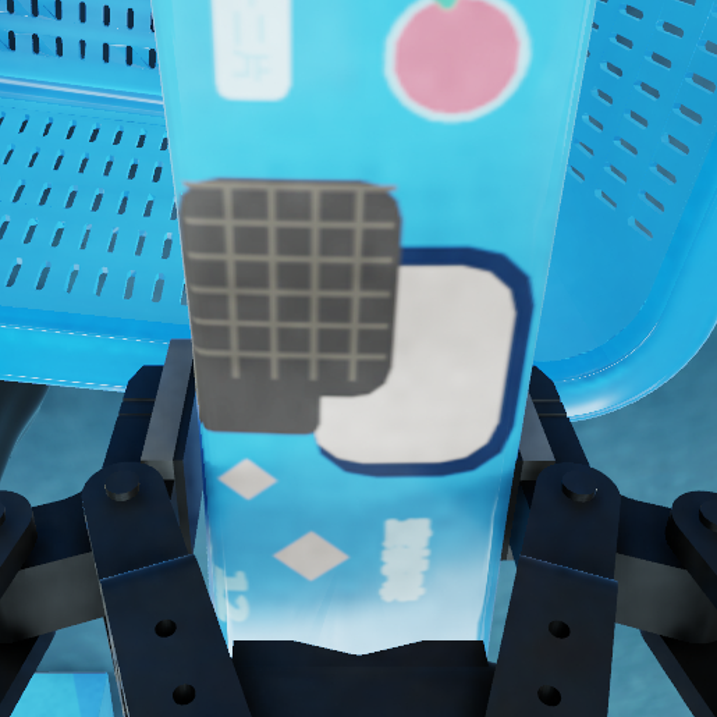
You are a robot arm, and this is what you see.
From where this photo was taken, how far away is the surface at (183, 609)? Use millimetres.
103 mm.
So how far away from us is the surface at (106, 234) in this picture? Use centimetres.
23.6 cm.
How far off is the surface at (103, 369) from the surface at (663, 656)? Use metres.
0.145 m.
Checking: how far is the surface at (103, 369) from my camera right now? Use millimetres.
217 mm.
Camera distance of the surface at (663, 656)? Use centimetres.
13.4 cm.
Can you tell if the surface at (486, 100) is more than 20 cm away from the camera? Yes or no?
No.
